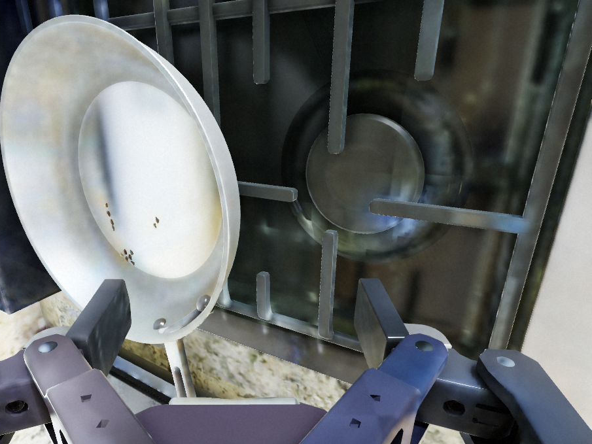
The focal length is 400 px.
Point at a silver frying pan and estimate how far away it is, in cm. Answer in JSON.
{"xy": [137, 183], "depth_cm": 37.6}
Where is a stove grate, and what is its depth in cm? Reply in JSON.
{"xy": [553, 130], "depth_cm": 20.4}
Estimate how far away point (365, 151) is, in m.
0.29
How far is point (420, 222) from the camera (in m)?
0.29
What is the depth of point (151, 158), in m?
0.35
